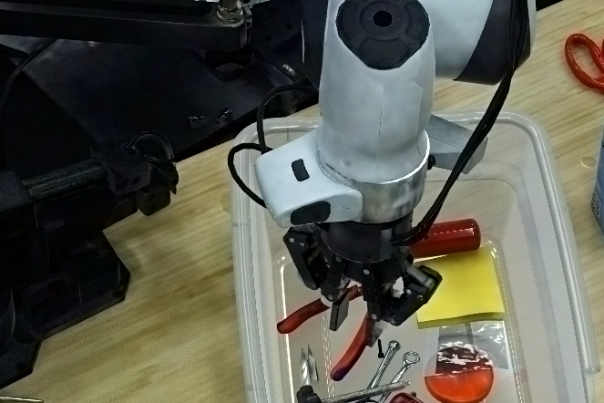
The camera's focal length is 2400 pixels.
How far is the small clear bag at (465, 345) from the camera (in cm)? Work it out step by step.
True span ≈ 7.1 cm
Endpoints: (424, 350), (505, 342)
Span in pixels = √((505 − 424)² + (350 − 342)²) = 81 px
Depth = focal length × true span / span in pixels = 2400 × 7.1 / 81 = 210.4 cm
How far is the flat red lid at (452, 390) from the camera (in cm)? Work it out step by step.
True span ≈ 5.3 cm
Endpoints: (430, 393), (491, 385)
Span in pixels = √((491 − 430)² + (393 − 385)²) = 62 px
Depth = focal length × true span / span in pixels = 2400 × 5.3 / 62 = 205.2 cm
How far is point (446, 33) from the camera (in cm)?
183.5
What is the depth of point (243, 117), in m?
2.243
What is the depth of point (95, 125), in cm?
221.8
